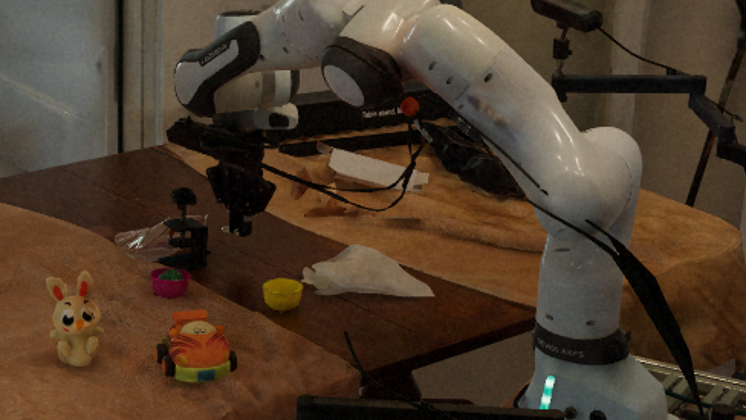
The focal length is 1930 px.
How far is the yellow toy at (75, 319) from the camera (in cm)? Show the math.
Real size ~ 6.3 cm
Edge pixels: (53, 323), (100, 315)
Size in pixels = sqrt((100 - 53)**2 + (323 - 315)**2) = 48 px
Distance = focal length * real size / size in pixels = 1930 * 6.3 / 48 = 253.3 cm
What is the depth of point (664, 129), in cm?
482.9
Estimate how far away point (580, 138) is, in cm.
240.9
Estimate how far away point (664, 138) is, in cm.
483.5
